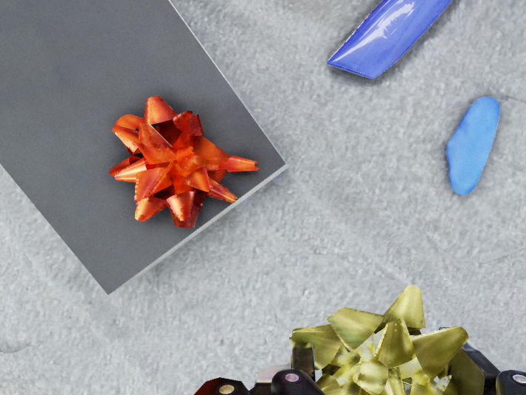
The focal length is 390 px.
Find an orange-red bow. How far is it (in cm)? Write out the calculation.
Pixel: (173, 149)
Edges: (115, 123), (205, 197)
Apparent size = √((205 − 115)² + (197 − 123)²) = 117 px
Real size ≈ 5.8 cm
Distance from the camera = focal length × real size / apparent size = 390 × 5.8 / 117 = 19.3 cm
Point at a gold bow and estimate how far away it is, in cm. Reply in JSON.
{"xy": [394, 357], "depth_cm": 13.2}
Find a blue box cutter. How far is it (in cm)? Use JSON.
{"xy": [419, 11], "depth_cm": 24.4}
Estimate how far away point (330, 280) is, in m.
0.28
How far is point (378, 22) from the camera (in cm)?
24.7
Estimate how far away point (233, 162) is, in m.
0.21
